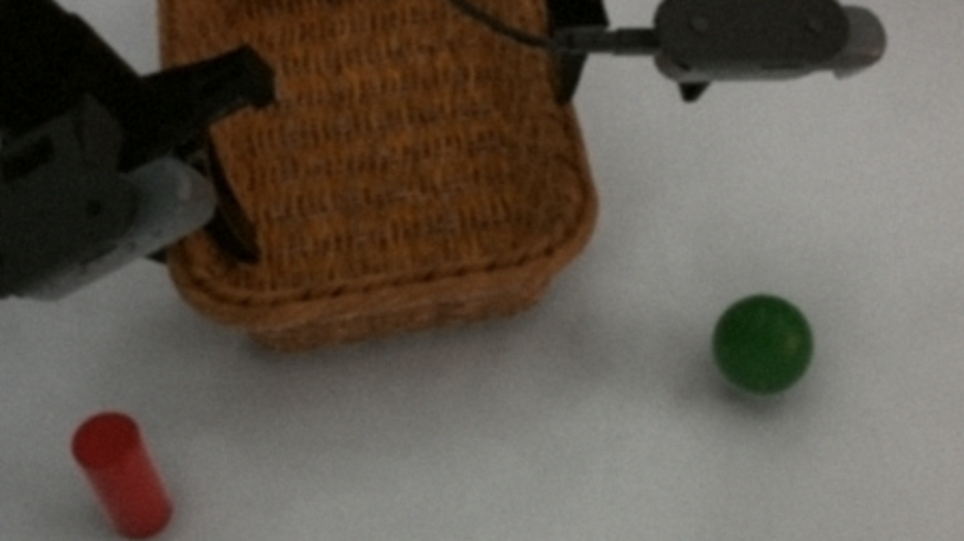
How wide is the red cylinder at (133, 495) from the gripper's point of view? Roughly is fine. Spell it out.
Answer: Three centimetres.
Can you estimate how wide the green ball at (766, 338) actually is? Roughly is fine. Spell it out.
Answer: Four centimetres.
